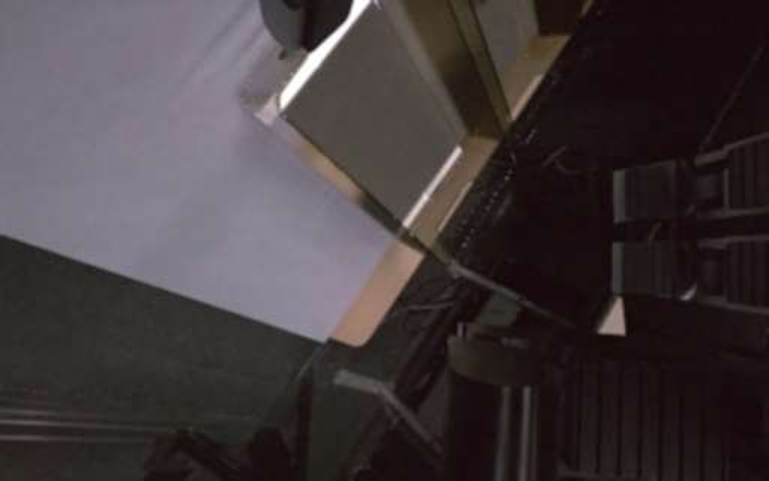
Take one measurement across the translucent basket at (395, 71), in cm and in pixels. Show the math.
Actual span ≈ 16.4 cm
Opposite edges: (335, 186), (463, 36)
Span in pixels = sqrt((463 - 335)^2 + (186 - 36)^2) = 197 px
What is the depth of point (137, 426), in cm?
88.8
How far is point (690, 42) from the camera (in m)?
1.027
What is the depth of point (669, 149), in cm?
104.8
